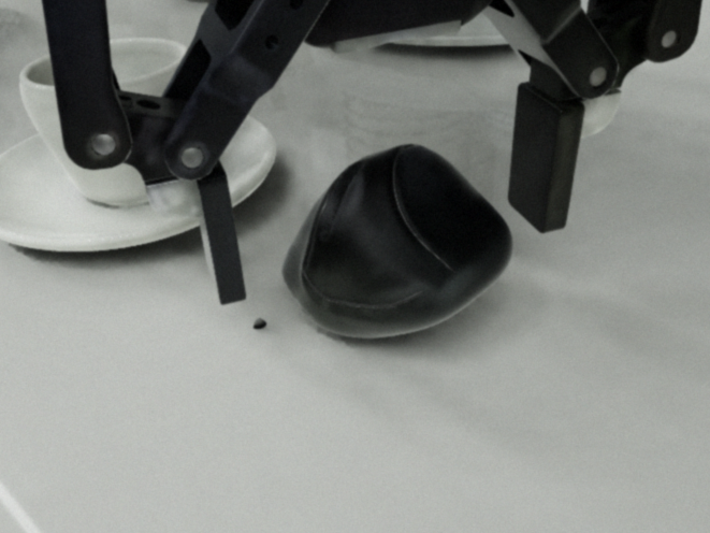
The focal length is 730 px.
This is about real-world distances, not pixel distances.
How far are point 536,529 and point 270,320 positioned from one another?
0.102 m

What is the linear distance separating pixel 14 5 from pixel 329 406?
22.06 inches

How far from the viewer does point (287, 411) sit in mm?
190

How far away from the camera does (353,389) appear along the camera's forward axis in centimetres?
19.7

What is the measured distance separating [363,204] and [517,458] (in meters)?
0.072

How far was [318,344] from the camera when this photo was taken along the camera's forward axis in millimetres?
213

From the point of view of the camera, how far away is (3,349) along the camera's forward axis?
0.712ft

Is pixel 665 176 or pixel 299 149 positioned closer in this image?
pixel 665 176

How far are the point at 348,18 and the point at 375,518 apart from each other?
110mm

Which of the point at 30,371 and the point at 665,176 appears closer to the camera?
the point at 30,371

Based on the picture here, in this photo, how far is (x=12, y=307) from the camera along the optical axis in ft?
0.773

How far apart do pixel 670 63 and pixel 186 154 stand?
310 millimetres

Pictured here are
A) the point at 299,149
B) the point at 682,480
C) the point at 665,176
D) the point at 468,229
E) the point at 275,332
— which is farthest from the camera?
the point at 299,149

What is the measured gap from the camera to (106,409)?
19.3cm

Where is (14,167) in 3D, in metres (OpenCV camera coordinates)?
(-0.144, -0.042, 0.299)

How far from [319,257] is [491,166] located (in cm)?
13.8

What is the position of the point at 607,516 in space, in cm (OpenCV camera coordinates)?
(5.5, 5.5, 16.0)

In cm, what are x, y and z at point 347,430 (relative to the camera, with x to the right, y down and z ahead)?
(-0.2, 4.2, 18.4)

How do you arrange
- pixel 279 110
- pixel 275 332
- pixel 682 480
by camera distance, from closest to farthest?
pixel 682 480
pixel 275 332
pixel 279 110

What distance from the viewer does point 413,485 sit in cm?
16.8

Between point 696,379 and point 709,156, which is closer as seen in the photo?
point 696,379

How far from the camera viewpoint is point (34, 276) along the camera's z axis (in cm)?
25.1

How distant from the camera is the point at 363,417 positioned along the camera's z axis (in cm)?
18.7
